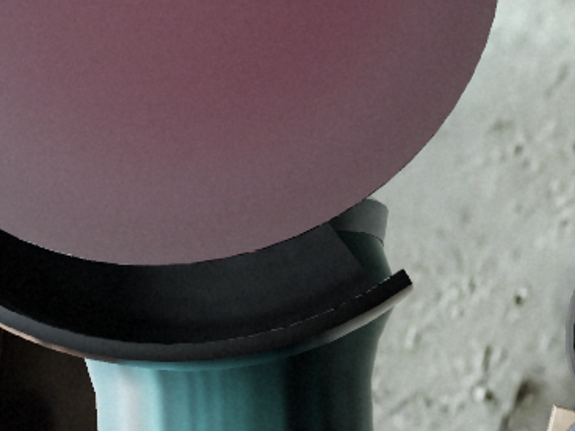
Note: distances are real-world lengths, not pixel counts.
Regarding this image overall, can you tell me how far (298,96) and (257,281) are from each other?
0.039 m

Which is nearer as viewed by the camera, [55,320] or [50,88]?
[50,88]

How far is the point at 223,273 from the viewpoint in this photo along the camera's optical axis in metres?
0.114

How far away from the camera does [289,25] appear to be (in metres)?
0.089

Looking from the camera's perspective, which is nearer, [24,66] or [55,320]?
[24,66]

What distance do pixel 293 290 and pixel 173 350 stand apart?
3.1 centimetres

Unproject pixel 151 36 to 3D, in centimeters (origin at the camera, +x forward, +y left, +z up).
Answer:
(8.9, 1.8, 2.4)

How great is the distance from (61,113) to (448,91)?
50mm

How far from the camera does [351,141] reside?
0.277ft

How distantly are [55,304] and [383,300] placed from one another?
5.7cm

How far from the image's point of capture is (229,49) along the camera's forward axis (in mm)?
88

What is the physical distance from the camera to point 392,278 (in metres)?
0.090

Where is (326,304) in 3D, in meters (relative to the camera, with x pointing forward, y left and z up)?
(0.112, -0.007, -0.015)

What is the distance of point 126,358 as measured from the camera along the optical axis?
0.089 metres

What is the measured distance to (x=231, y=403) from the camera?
11.5 cm

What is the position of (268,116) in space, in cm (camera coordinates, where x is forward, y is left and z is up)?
(8.6, 0.2, 1.3)

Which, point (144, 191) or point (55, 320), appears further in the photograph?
point (55, 320)

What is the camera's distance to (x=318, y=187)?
0.083m

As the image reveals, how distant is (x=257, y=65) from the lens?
87mm

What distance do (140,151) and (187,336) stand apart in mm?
39

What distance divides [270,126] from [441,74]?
0.023 meters
